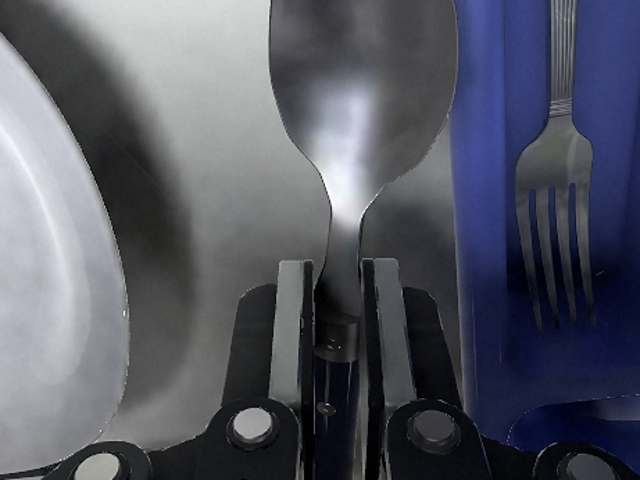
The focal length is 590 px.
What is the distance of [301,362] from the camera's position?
8.9 centimetres

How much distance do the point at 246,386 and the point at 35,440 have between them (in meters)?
0.180

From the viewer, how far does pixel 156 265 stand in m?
0.230

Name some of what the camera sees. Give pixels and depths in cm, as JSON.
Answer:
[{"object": "ribbed fork", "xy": [554, 146], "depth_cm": 18.9}]

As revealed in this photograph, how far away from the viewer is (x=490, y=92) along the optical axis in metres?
0.142

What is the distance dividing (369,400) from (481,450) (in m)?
0.016

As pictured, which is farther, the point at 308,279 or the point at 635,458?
the point at 635,458

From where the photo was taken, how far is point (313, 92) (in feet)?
0.326

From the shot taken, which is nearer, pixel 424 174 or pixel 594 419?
pixel 424 174

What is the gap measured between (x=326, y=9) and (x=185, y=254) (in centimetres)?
15.2

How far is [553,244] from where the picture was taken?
0.709 feet

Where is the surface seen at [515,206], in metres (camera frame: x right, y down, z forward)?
(0.068, -0.012, 0.205)

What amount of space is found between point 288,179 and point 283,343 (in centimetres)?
12.1

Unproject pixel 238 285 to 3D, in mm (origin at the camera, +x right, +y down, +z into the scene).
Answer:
(-32, 18, 233)

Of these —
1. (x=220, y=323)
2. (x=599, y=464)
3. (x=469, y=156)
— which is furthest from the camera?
(x=220, y=323)

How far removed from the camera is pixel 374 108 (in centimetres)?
9.9

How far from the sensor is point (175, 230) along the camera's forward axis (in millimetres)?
221

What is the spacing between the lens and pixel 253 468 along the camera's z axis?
7.3 centimetres
